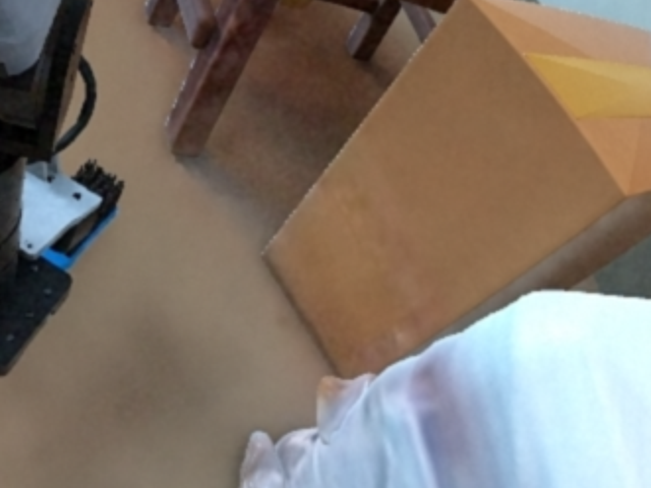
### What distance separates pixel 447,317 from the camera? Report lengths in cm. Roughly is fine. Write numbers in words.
Forty-two centimetres.

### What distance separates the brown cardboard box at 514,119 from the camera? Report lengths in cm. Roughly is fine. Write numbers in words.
Thirty-four centimetres.

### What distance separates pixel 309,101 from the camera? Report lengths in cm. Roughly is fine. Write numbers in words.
Seventy centimetres.

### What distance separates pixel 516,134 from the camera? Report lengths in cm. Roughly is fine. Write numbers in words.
Thirty-four centimetres.

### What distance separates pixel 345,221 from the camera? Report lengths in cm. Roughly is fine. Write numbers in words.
Forty-six centimetres.

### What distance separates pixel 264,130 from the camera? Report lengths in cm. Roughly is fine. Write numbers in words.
Sixty-four centimetres.

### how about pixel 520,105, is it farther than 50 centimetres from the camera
No.

